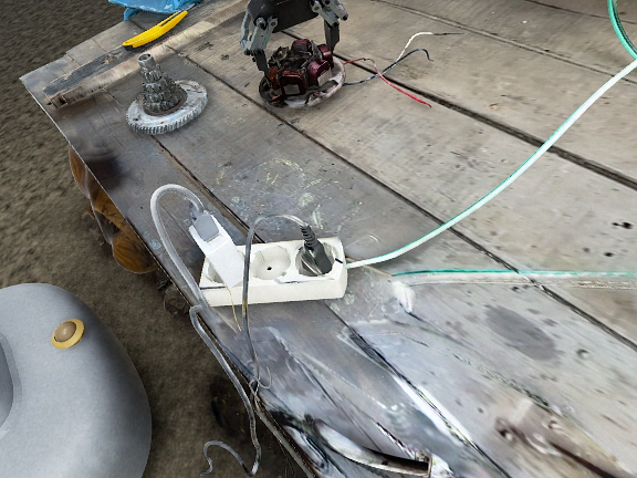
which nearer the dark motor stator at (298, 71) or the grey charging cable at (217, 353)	grey charging cable
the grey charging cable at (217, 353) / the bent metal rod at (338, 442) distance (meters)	0.174
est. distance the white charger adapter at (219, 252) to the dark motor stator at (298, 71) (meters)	0.308
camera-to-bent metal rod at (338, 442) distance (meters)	0.333
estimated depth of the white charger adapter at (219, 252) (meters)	0.394
